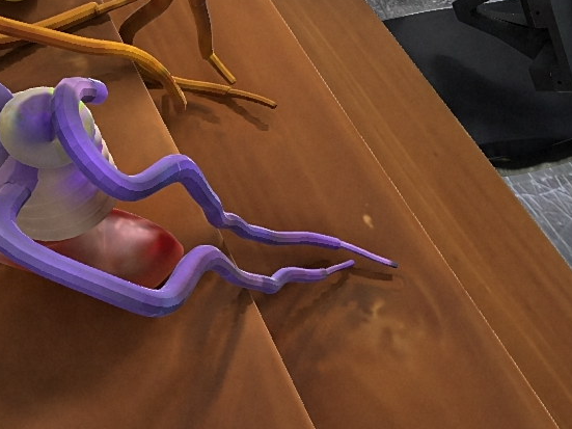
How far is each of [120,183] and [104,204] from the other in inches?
1.02

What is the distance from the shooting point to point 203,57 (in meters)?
0.251

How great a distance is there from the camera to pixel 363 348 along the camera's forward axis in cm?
22.1

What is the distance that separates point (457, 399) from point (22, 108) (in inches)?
6.45

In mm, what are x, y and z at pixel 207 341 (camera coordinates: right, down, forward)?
(-17, 30, 170)

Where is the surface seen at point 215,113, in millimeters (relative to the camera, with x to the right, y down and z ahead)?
(-27, -42, 264)

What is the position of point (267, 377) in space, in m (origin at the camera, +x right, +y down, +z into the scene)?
(-0.003, 0.039, 0.166)

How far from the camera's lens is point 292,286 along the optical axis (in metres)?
0.231

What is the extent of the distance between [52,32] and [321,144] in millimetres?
108

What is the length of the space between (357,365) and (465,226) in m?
0.111

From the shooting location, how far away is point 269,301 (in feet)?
0.747

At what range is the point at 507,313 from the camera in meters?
0.280

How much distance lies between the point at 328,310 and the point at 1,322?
0.098 meters

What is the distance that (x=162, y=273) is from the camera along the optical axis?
159 mm

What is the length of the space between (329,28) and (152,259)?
0.243 m

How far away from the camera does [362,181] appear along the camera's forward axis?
0.828 ft

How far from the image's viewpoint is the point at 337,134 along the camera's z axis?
10.34 inches

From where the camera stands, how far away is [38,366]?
0.167m
